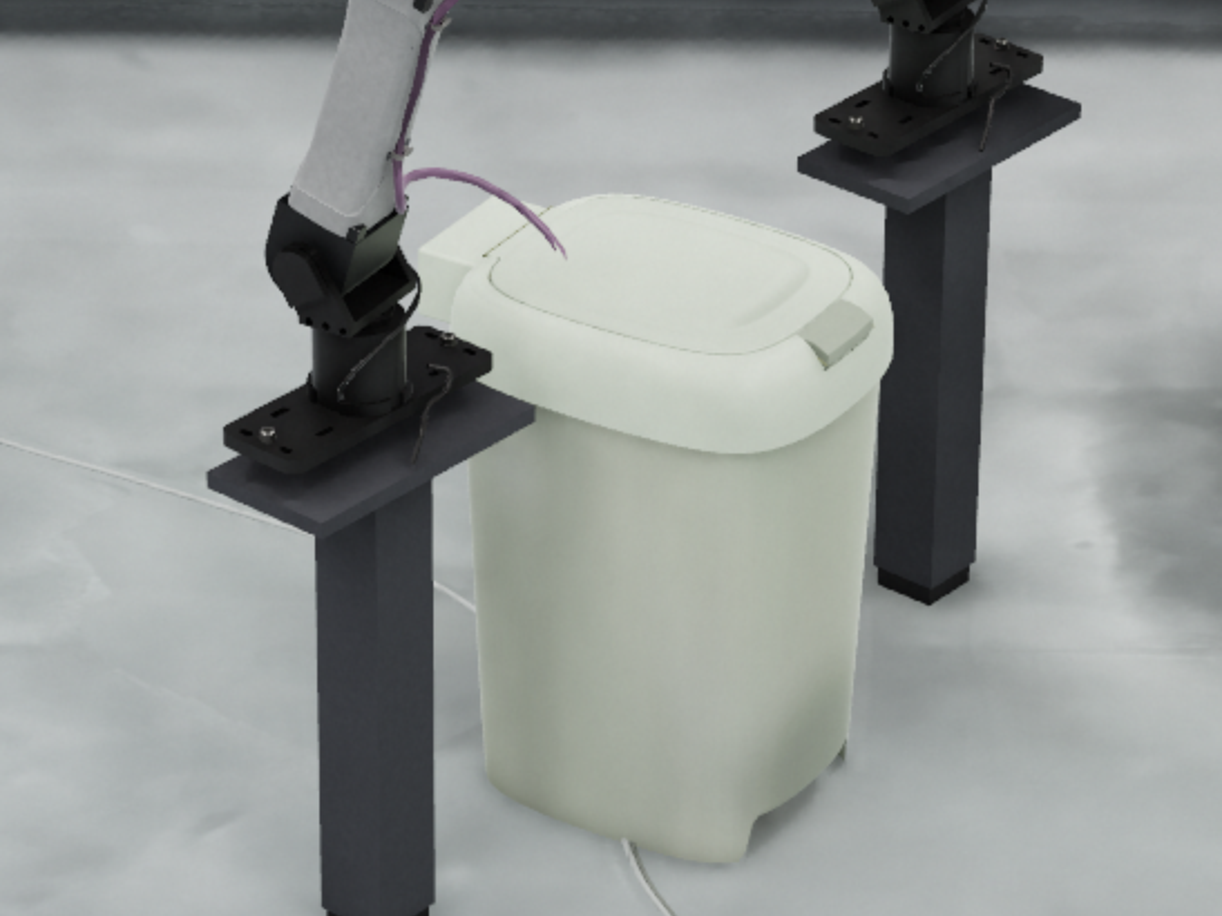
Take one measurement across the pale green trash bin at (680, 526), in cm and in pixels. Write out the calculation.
True size ~ 46.2 cm
Opposite edges: (655, 198), (655, 850)
Size in the image = 850 - 198 = 652 px
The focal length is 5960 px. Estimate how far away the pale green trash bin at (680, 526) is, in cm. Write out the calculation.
Depth = focal length * true size / size in the image = 5960 * 46.2 / 652 = 422.3 cm
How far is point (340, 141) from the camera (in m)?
3.838
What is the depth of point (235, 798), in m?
4.279
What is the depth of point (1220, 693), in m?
4.444
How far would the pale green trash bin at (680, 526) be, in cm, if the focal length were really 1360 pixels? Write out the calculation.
Depth = focal length * true size / size in the image = 1360 * 46.2 / 652 = 96.4 cm
